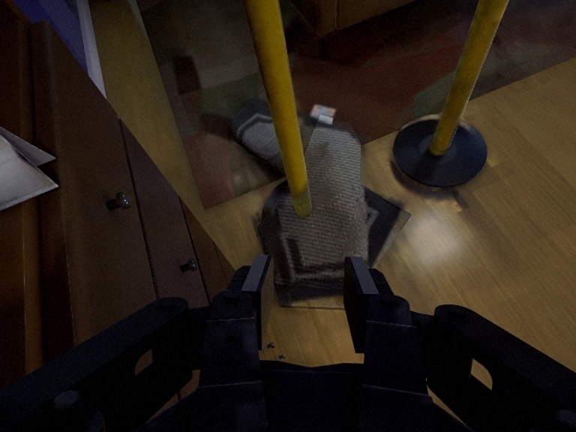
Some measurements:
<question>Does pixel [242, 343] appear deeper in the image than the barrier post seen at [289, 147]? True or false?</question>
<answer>False.</answer>
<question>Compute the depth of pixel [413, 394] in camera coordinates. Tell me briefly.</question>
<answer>Roughly 2.6 inches from the viewpoint.</answer>
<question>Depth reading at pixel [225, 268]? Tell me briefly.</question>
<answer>About 30.0 inches.</answer>
